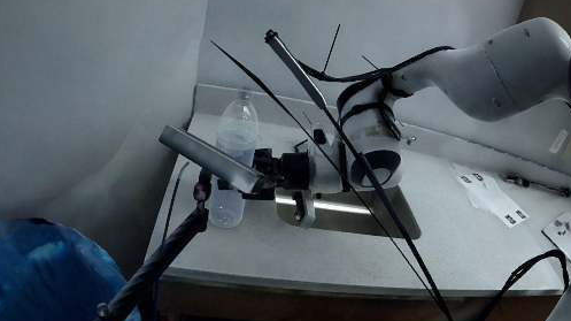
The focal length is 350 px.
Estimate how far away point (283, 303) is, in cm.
72.6
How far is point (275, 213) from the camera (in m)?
0.78
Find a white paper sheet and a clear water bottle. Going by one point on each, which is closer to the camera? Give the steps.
White paper sheet: at (487, 186), depth: about 113.3 cm
Clear water bottle: at (234, 138), depth: about 56.9 cm
Compare the depths: 56.9 < 113.3
Closer: clear water bottle
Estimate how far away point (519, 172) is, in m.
1.26
